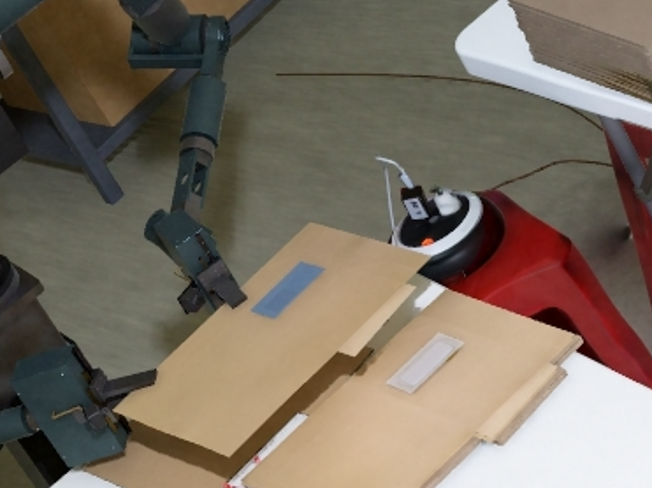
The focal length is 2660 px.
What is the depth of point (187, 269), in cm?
339.5
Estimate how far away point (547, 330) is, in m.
3.139
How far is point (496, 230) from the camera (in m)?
3.887
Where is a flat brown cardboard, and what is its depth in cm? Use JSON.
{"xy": [331, 313], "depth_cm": 321.5}
